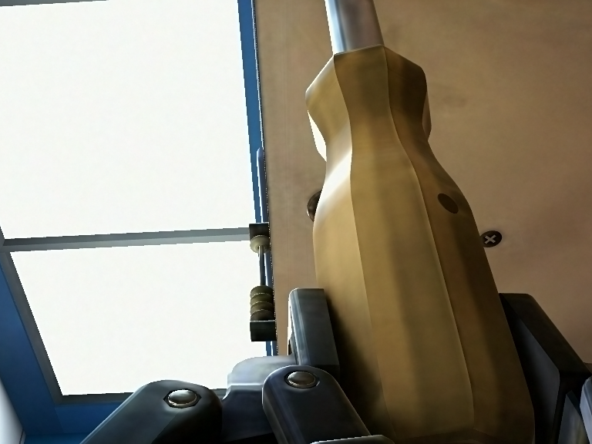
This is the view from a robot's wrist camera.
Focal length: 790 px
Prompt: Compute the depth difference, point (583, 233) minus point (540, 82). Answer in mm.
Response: roughly 67mm

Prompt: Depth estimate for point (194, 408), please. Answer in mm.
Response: roughly 114mm

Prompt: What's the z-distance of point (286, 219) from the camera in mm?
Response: roughly 420mm

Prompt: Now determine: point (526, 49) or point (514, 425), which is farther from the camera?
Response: point (526, 49)

